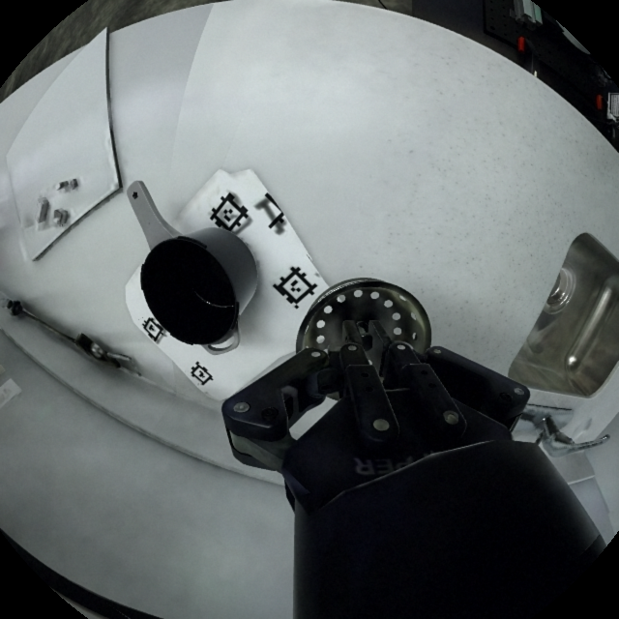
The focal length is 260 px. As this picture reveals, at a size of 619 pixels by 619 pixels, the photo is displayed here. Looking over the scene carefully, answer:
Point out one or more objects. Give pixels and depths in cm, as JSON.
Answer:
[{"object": "black pot", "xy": [181, 299], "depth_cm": 29.6}, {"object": "faucet lever handle", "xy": [557, 441], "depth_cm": 26.9}, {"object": "white board", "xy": [57, 176], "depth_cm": 25.4}]

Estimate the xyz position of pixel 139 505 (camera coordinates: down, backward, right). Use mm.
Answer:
(277, -242, -240)

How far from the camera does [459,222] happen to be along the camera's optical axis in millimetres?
239

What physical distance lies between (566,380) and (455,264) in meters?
0.503

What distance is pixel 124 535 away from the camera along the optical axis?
192mm

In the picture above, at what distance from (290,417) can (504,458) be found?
0.087 m

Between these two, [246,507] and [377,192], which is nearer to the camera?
[377,192]

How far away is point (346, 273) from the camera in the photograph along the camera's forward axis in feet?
0.934

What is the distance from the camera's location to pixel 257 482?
1.106 feet

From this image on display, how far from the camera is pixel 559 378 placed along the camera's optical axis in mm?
388

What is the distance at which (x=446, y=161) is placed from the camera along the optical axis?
0.213m

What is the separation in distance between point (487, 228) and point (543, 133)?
15.1cm

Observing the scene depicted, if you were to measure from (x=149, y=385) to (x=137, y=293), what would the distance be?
197mm

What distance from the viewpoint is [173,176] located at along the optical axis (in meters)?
0.256

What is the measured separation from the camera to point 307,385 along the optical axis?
0.123 meters

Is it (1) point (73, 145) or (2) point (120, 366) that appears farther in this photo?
(2) point (120, 366)

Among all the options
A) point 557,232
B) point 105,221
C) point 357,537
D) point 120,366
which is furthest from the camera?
point 120,366

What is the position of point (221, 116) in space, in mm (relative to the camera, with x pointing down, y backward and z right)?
(-210, -220, -95)
